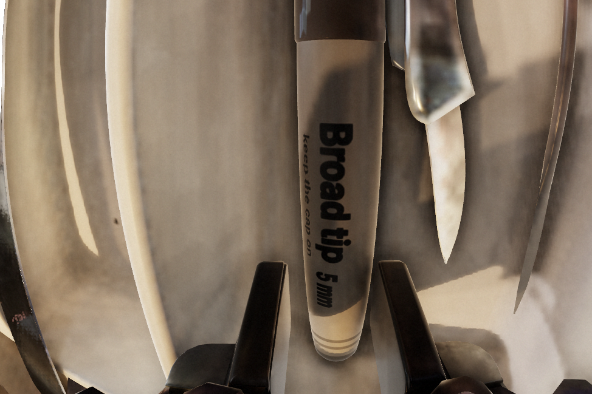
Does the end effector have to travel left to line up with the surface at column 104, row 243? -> Yes
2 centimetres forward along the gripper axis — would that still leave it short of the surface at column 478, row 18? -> No
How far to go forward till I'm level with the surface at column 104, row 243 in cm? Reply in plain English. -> Roughly 2.8 centimetres.
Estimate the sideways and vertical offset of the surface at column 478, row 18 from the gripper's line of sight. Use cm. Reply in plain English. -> It needs 3.3 centimetres to the right and 6.9 centimetres up.
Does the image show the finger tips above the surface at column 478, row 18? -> No.
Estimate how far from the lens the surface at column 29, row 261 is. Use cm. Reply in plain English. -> The surface at column 29, row 261 sits about 9.7 centimetres away.
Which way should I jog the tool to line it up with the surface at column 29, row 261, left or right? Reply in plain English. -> Left.
